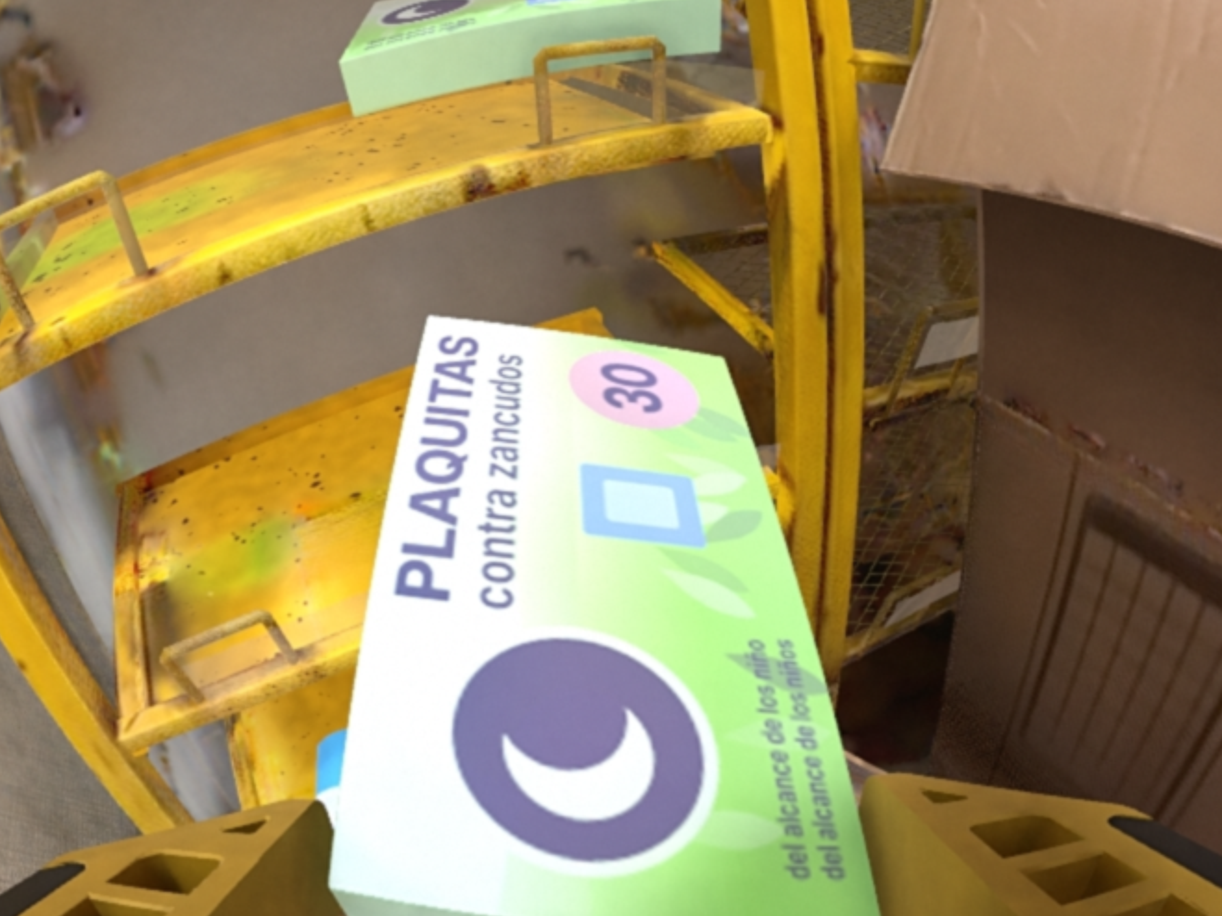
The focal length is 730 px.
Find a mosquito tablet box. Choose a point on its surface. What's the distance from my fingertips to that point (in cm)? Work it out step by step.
Where the fingertips would meet: at (596, 821), depth ≈ 9.3 cm
Mosquito tablet box: at (547, 483), depth ≈ 12.7 cm
Forward = object depth - fingertip depth = 12.7 - 9.3 = 3.4 cm
Right of the fingertips ≈ -0.8 cm
Down from the fingertips ≈ -4.8 cm
Total distance = sqrt(forward^2 + right^2 + down^2) = sqrt(3.4^2 + (-0.8)^2 + (-4.8)^2) = 5.9 cm
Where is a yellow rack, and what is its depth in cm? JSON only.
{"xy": [193, 597], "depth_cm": 30.8}
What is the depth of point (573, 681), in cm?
10.2
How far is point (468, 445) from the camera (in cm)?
13.1
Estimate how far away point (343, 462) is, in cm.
36.0
